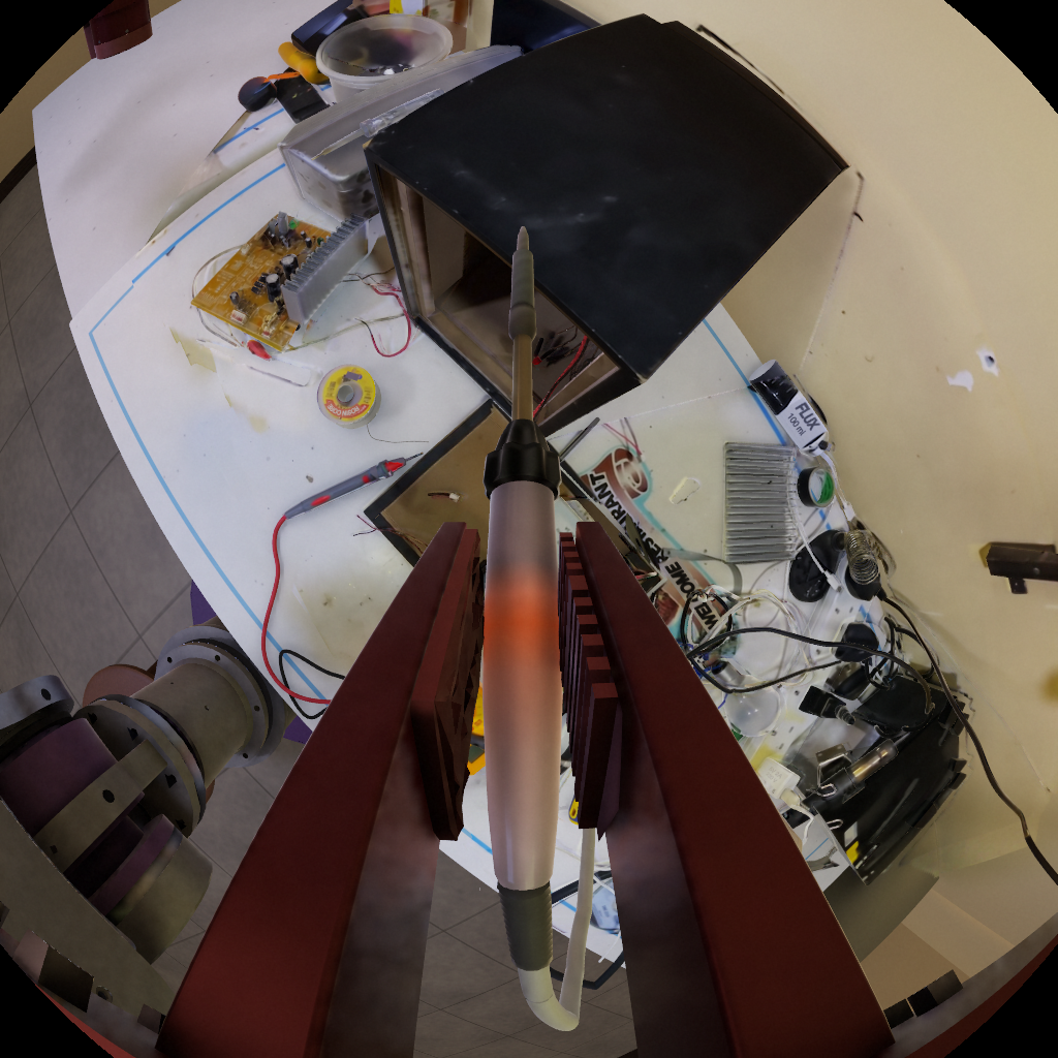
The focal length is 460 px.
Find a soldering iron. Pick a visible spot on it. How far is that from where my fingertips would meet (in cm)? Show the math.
Where the fingertips would meet: at (521, 584), depth: about 7.9 cm
Soldering iron: at (529, 676), depth: about 6.9 cm
Ahead = object depth - fingertip depth = 6.9 - 7.9 = -1.0 cm
Right of the fingertips: about 0.1 cm
Down from the fingertips: about 1.3 cm
Straight-line distance = sqrt(ahead^2 + right^2 + down^2) = sqrt((-1.0)^2 + 0.1^2 + 1.3^2) = 1.6 cm
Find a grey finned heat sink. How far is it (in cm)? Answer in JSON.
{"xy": [765, 506], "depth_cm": 44.2}
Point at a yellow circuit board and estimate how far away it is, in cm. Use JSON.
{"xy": [308, 258], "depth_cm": 30.1}
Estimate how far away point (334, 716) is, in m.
0.03
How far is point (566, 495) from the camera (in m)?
0.40
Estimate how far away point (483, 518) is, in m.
0.39
